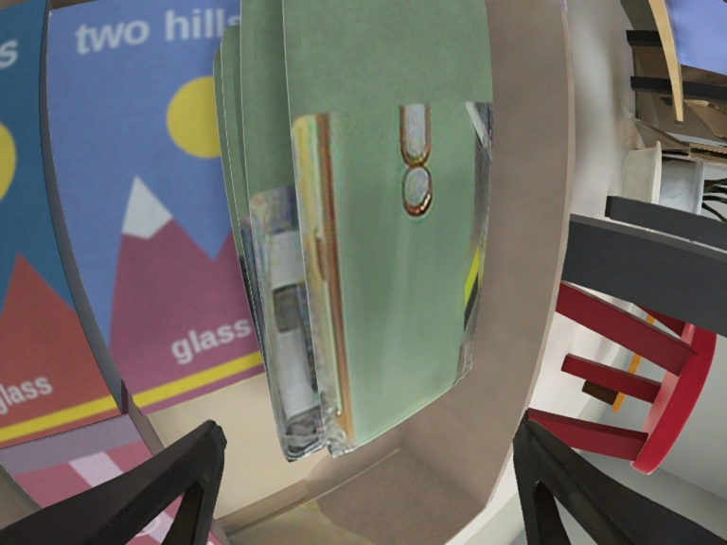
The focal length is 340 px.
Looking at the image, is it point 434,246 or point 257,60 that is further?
point 434,246

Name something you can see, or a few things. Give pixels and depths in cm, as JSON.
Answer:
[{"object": "red stool", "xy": [670, 402], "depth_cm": 27.6}, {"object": "brown cardboard sheets", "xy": [710, 152], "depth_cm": 49.3}, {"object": "white basin", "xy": [643, 180], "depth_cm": 59.4}]

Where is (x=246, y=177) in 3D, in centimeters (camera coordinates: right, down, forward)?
(-3.8, -3.1, 10.2)

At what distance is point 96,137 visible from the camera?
86 mm

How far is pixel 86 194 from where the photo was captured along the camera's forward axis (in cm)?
8.9

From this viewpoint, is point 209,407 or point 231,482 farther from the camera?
point 231,482

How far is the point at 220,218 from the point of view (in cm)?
12.4

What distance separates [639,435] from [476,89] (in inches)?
19.83

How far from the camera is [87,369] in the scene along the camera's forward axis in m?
0.102

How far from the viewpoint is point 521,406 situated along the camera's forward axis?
7.29 inches

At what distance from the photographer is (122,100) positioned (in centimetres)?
8.7

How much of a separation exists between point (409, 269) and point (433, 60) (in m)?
0.079

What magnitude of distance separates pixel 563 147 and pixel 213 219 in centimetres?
15.9

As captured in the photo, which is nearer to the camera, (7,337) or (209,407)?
(7,337)

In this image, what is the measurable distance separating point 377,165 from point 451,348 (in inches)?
4.06

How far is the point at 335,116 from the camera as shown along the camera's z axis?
0.292 feet

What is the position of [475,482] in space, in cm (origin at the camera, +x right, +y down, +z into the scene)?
(9.4, 17.6, 23.2)

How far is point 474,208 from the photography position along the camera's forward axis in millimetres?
140
